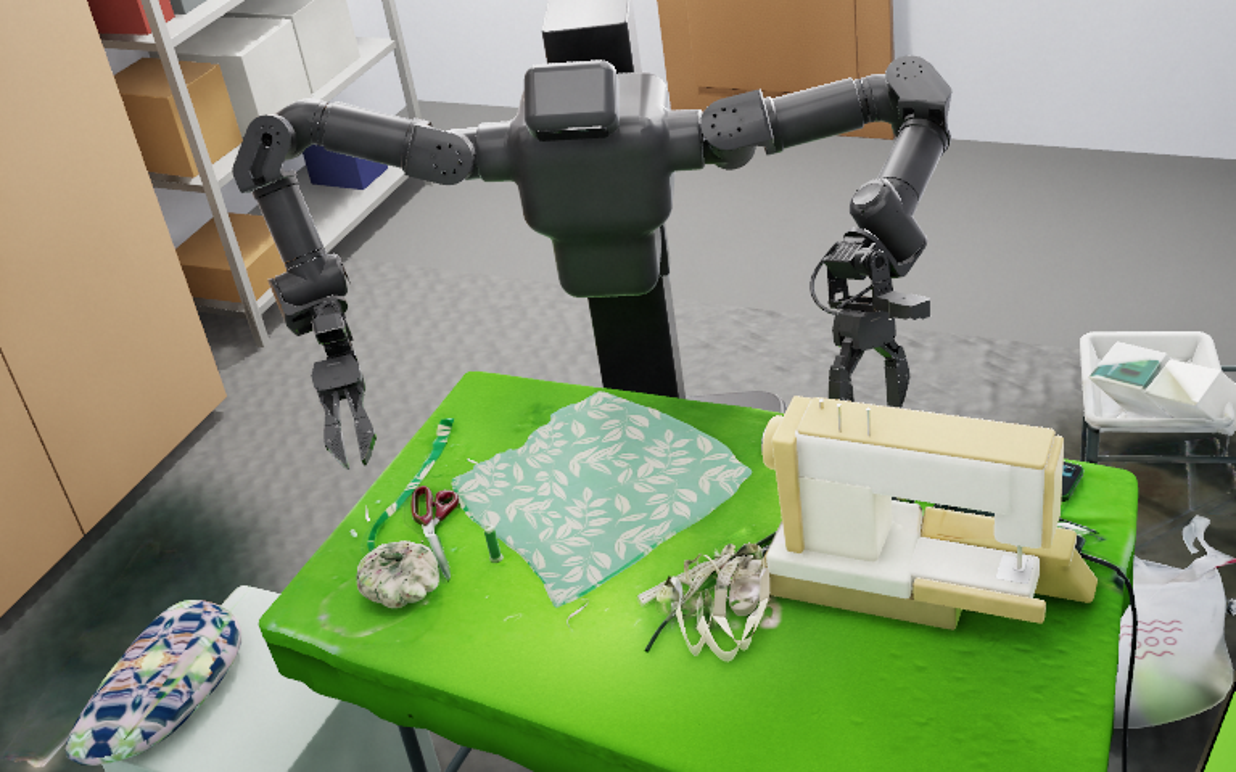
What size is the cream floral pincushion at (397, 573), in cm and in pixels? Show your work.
Real size ≈ 12.3 cm
Opposite edges: (357, 579), (437, 569)
Apparent size = √((437 − 357)² + (579 − 569)²) = 81 px
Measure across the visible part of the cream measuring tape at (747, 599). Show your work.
Real size ≈ 15.6 cm
Opposite edges: (681, 630), (766, 567)
Apparent size = √((766 − 681)² + (630 − 567)²) = 106 px
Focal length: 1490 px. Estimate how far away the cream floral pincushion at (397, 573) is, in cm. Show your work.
Distance = focal length × real size / apparent size = 1490 × 12.3 / 81 = 226.3 cm
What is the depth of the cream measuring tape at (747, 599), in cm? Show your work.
Distance = focal length × real size / apparent size = 1490 × 15.6 / 106 = 219.3 cm
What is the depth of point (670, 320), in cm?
294.0
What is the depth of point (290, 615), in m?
2.300
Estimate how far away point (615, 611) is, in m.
2.210
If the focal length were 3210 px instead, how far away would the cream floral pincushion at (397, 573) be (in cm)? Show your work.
Distance = focal length × real size / apparent size = 3210 × 12.3 / 81 = 487.4 cm
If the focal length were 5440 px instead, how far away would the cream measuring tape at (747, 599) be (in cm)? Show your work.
Distance = focal length × real size / apparent size = 5440 × 15.6 / 106 = 800.6 cm
